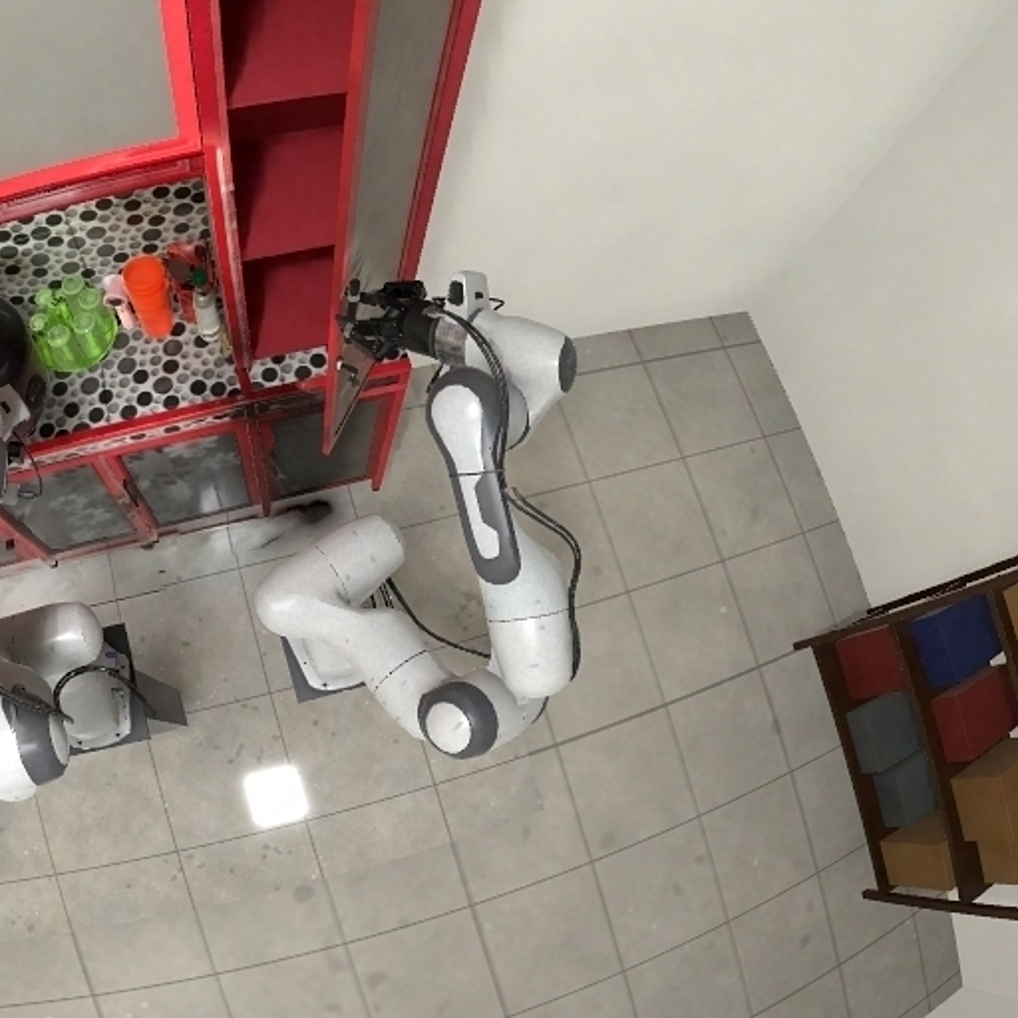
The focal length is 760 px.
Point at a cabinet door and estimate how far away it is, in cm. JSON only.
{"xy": [166, 500], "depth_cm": 200.6}
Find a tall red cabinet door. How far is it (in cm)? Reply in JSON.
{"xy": [388, 164], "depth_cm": 94.9}
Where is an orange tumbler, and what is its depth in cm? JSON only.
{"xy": [158, 311], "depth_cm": 152.2}
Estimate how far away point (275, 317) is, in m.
1.672
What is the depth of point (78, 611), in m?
1.060
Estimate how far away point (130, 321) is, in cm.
160.0
